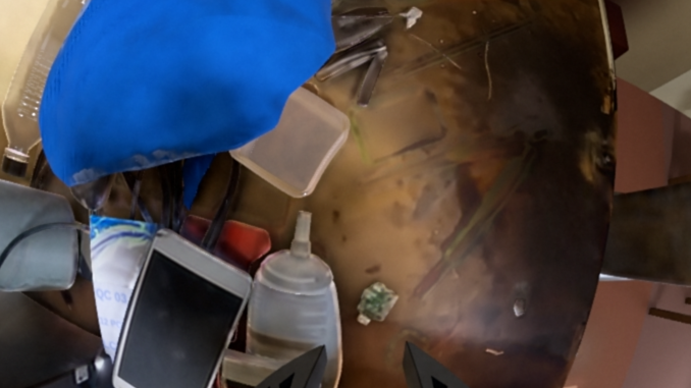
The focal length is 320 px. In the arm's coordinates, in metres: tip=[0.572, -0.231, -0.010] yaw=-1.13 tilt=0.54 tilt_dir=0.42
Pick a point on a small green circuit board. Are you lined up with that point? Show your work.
Small green circuit board: at (380, 299)
Spot straight below the gripper: (364, 298)
Gap right in the image ≈ 0.011 m
Gap up in the image ≈ -0.001 m
Image right, in the arm's axes = (cos(yaw), sin(yaw)) = (cos(-1.13), sin(-1.13)) = (0.427, -0.904)
Image up, in the arm's axes = (-sin(yaw), cos(yaw)) = (0.904, 0.427)
Move = gap right × image right + gap up × image up = 0.011 × (0.427, -0.904) + (-0.001) × (0.904, 0.427) = (0.004, -0.010) m
Target = tip + move = (0.572, -0.231) + (0.004, -0.010) = (0.576, -0.241) m
Distance to move = √(0.004² + (-0.010)²) = 0.011 m
Lined up (within 0.02 m)? 0.011 < 0.02, so yes
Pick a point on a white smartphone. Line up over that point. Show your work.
White smartphone: at (165, 347)
Spot straight below the gripper: (364, 298)
Gap right in the image ≈ -0.132 m
Gap up in the image ≈ -0.043 m
Image right, in the arm's axes = (cos(yaw), sin(yaw)) = (cos(-1.13), sin(-1.13)) = (0.427, -0.904)
Image up, in the arm's axes = (-sin(yaw), cos(yaw)) = (0.904, 0.427)
Move = gap right × image right + gap up × image up = -0.132 × (0.427, -0.904) + (-0.043) × (0.904, 0.427) = (-0.095, 0.101) m
Target = tip + move = (0.572, -0.231) + (-0.095, 0.101) = (0.477, -0.130) m
Distance to move = √((-0.095)² + 0.101²) = 0.139 m
Lined up before the move (within 0.02 m)? 0.139 ≥ 0.02, so no
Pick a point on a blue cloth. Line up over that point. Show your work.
Blue cloth: at (174, 73)
Spot straight below the gripper: (364, 298)
Gap right in the image ≈ -0.074 m
Gap up in the image ≈ 0.105 m
Image right, in the arm's axes = (cos(yaw), sin(yaw)) = (cos(-1.13), sin(-1.13)) = (0.427, -0.904)
Image up, in the arm's axes = (-sin(yaw), cos(yaw)) = (0.904, 0.427)
Move = gap right × image right + gap up × image up = -0.074 × (0.427, -0.904) + 0.105 × (0.904, 0.427) = (0.063, 0.112) m
Target = tip + move = (0.572, -0.231) + (0.063, 0.112) = (0.635, -0.119) m
Distance to move = √(0.063² + 0.112²) = 0.129 m
Lined up before the move (within 0.02 m)? 0.129 ≥ 0.02, so no
